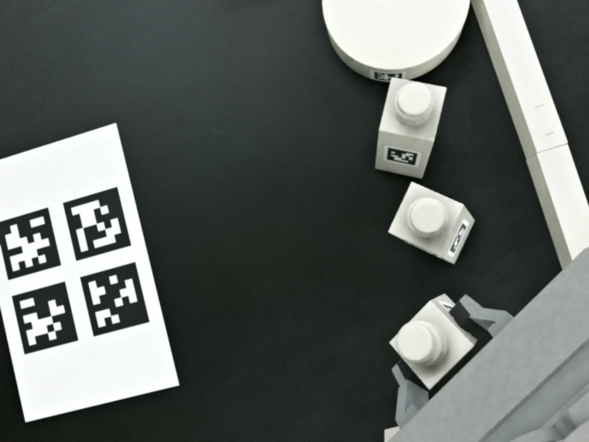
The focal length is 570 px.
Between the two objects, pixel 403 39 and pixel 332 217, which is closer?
pixel 403 39

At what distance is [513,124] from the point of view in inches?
15.85

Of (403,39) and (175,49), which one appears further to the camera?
(175,49)

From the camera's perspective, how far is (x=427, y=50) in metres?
0.384

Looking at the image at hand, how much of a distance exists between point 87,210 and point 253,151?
14.1 cm

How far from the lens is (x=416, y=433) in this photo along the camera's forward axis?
28.8cm

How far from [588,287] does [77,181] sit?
1.200 feet

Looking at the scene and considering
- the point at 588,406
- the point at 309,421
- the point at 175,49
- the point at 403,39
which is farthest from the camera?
the point at 175,49

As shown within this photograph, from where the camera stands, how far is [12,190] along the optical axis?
0.461 meters

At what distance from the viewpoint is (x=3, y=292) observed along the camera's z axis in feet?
1.506

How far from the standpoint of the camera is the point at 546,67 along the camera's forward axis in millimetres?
401

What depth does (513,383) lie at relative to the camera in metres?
0.261

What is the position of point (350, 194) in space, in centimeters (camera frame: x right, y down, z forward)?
(4.1, -1.9, 41.9)

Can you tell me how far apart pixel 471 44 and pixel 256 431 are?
32.1 cm

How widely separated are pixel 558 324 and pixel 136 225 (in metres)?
0.307

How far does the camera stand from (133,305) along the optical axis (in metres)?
0.441

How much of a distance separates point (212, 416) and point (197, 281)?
0.334ft

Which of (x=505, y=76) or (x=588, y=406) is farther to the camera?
(x=505, y=76)

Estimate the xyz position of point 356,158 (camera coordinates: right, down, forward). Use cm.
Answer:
(4.6, -4.6, 41.9)

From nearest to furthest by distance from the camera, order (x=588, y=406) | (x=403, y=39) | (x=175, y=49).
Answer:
1. (x=588, y=406)
2. (x=403, y=39)
3. (x=175, y=49)

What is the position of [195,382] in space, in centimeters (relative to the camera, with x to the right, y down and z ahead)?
(-7.4, 12.1, 43.1)

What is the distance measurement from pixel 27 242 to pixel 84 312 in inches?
2.90

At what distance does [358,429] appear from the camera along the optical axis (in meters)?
0.411
